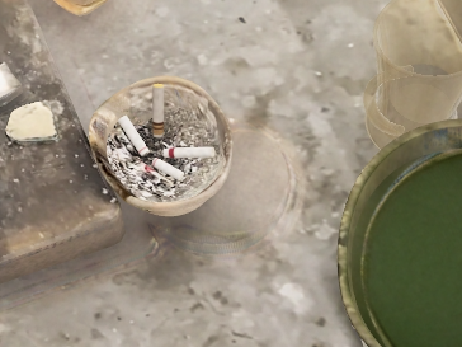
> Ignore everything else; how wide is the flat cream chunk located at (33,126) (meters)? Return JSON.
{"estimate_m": 0.03}
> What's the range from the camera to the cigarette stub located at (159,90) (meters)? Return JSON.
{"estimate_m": 1.67}
